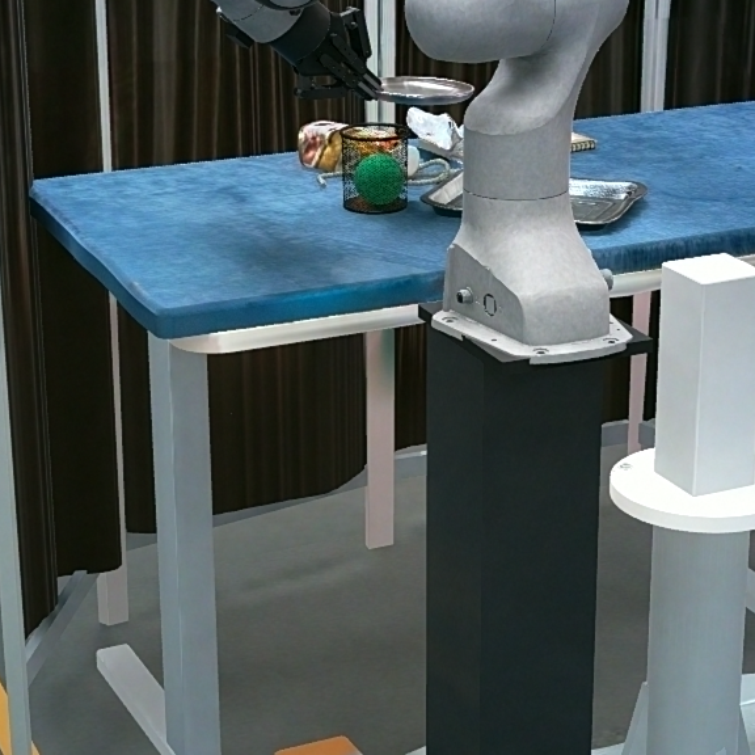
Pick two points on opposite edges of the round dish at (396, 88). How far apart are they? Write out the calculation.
True span ≈ 12.0 cm
Opposite edges: (374, 91), (473, 91)
Span in the image = 473 − 374 = 99 px
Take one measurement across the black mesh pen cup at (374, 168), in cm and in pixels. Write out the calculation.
True span ≈ 8.1 cm
Opposite edges: (342, 168), (407, 168)
Span in the image = 407 − 342 = 65 px
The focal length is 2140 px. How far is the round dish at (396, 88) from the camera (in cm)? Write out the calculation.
Depth = focal length × true span / span in the image = 2140 × 12.0 / 99 = 259.4 cm
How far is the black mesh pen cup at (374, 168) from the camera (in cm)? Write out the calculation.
Depth = focal length × true span / span in the image = 2140 × 8.1 / 65 = 266.7 cm
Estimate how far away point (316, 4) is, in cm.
243.5
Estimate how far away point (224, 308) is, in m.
2.329
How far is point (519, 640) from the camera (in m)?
2.310
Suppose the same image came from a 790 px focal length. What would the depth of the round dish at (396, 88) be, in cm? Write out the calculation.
Depth = focal length × true span / span in the image = 790 × 12.0 / 99 = 95.8 cm
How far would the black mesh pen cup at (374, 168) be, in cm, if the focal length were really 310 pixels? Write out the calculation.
Depth = focal length × true span / span in the image = 310 × 8.1 / 65 = 38.6 cm
